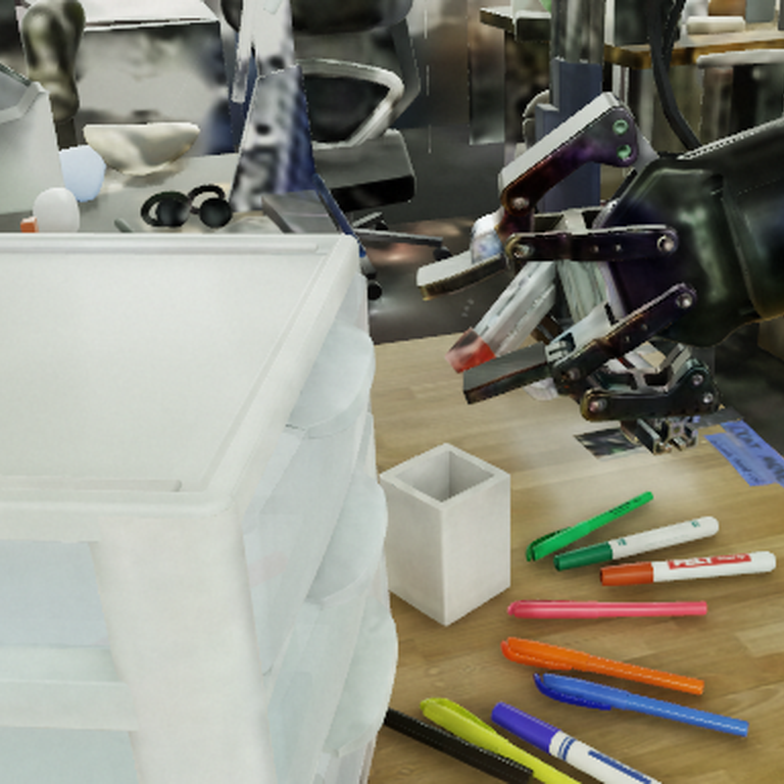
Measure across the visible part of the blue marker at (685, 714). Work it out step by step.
Actual size ≈ 7.3 cm
Edge pixels: (626, 700), (746, 730)
Size in the image = √((746 - 626)² + (730 - 700)²) = 124 px
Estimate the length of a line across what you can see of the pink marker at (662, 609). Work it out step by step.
Actual size ≈ 7.5 cm
Edge pixels: (598, 609), (705, 609)
Size in the image = 705 - 598 = 107 px
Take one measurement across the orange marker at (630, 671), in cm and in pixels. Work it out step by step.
Actual size ≈ 7.3 cm
Edge pixels: (588, 662), (701, 688)
Size in the image = √((701 - 588)² + (688 - 662)²) = 116 px
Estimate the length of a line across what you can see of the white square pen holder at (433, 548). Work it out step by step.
Actual size ≈ 12.5 cm
Edge pixels: (441, 445), (455, 620)
Size in the image = √((455 - 441)² + (620 - 445)²) = 176 px
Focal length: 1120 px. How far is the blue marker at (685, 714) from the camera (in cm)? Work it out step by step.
Distance from the camera = focal length · actual size / size in the image = 1120 · 7.3 / 124 = 65.9 cm
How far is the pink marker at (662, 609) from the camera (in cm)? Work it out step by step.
Distance from the camera = focal length · actual size / size in the image = 1120 · 7.5 / 107 = 78.5 cm
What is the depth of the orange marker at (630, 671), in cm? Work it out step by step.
Distance from the camera = focal length · actual size / size in the image = 1120 · 7.3 / 116 = 70.5 cm
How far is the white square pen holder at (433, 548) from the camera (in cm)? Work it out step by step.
Distance from the camera = focal length · actual size / size in the image = 1120 · 12.5 / 176 = 79.5 cm
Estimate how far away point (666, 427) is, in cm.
98.6
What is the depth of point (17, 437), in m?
0.406
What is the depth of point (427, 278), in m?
0.458
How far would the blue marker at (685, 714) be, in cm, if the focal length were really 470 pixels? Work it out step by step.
Distance from the camera = focal length · actual size / size in the image = 470 · 7.3 / 124 = 27.7 cm
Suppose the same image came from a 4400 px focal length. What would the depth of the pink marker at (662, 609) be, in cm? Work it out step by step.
Distance from the camera = focal length · actual size / size in the image = 4400 · 7.5 / 107 = 308.4 cm
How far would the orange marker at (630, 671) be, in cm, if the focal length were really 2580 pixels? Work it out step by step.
Distance from the camera = focal length · actual size / size in the image = 2580 · 7.3 / 116 = 162.4 cm
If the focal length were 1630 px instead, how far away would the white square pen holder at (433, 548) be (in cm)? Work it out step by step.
Distance from the camera = focal length · actual size / size in the image = 1630 · 12.5 / 176 = 115.8 cm
